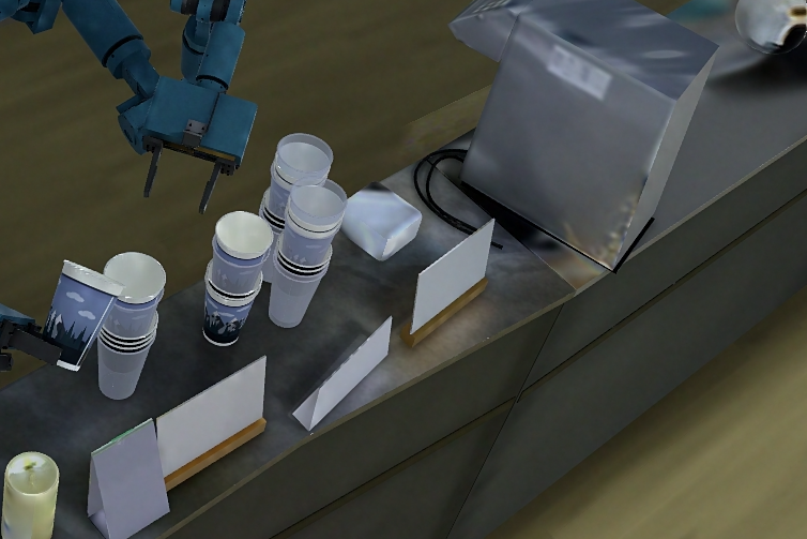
In this image, is the folded sign near (123, 496) narrower than 0.31 m? yes
Estimate the distance from the camera to the grey box machine near (606, 78). Use m. Number only. 2.4
